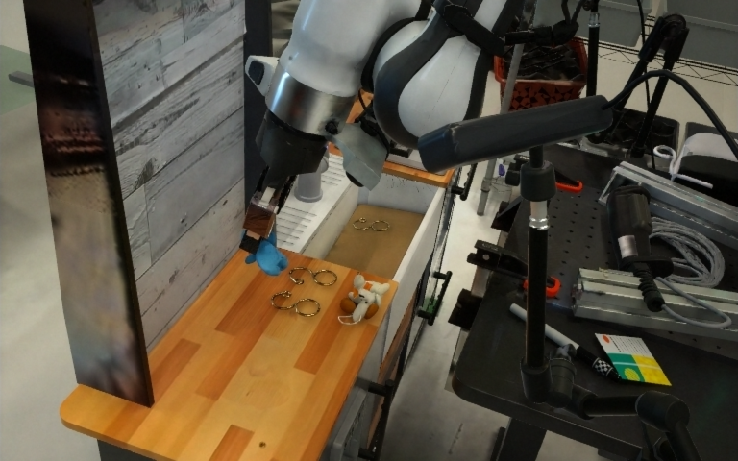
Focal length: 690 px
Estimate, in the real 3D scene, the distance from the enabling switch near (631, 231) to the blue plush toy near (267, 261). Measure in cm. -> 44.9
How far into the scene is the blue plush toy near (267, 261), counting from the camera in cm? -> 81.2
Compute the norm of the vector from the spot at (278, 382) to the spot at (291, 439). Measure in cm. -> 8.6
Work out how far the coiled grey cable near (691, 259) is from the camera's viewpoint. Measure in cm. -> 86.9
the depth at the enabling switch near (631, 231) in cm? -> 85.3
